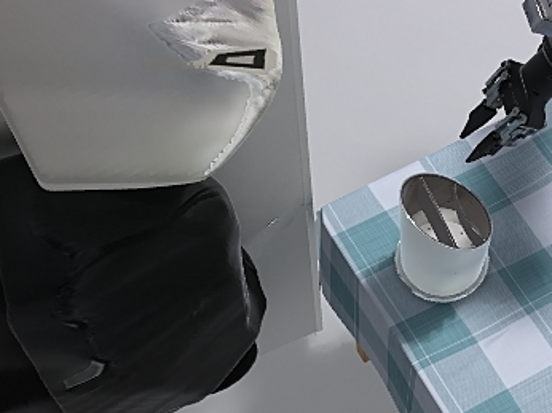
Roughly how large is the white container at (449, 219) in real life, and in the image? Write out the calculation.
Physical size ≈ 15.4 cm
Edge pixels: (445, 175), (445, 295)
Size in pixels = 295 - 175 = 120 px
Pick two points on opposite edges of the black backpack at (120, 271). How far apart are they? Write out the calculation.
Physical size ≈ 27.5 cm
Edge pixels: (6, 313), (240, 228)
Size in pixels = √((240 - 6)² + (313 - 228)²) = 249 px
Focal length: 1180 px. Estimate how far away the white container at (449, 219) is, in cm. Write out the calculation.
Depth = focal length · physical size / size in pixels = 1180 · 15.4 / 120 = 151.4 cm
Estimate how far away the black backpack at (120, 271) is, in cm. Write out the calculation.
Depth = focal length · physical size / size in pixels = 1180 · 27.5 / 249 = 130.3 cm
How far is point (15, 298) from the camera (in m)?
1.246
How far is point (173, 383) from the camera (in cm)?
148.5
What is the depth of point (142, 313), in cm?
133.9
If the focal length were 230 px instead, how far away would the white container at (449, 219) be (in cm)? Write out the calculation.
Depth = focal length · physical size / size in pixels = 230 · 15.4 / 120 = 29.5 cm
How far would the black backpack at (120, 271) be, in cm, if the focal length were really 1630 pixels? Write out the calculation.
Depth = focal length · physical size / size in pixels = 1630 · 27.5 / 249 = 180.0 cm
